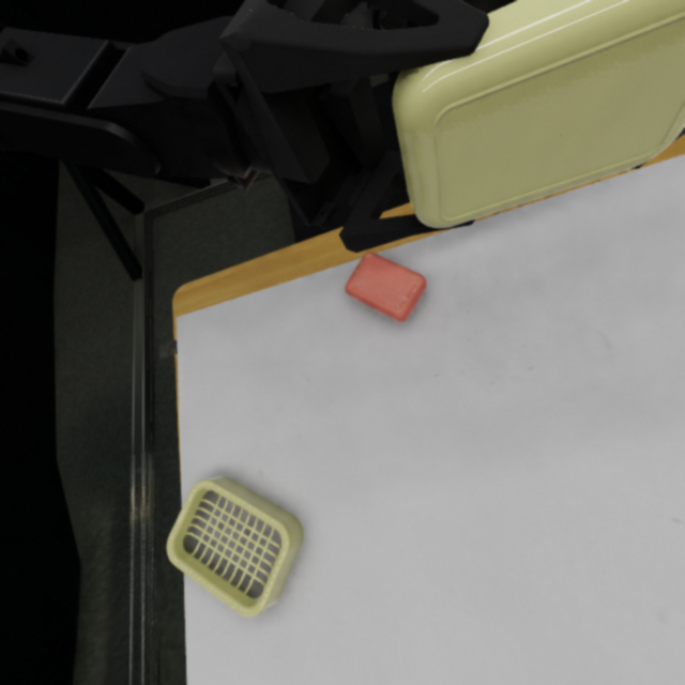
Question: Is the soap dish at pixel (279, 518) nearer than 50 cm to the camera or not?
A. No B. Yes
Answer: B.

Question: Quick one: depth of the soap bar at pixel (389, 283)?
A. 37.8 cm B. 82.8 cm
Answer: A.

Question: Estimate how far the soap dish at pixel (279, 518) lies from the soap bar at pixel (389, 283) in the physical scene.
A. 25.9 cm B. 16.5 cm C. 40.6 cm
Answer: A.

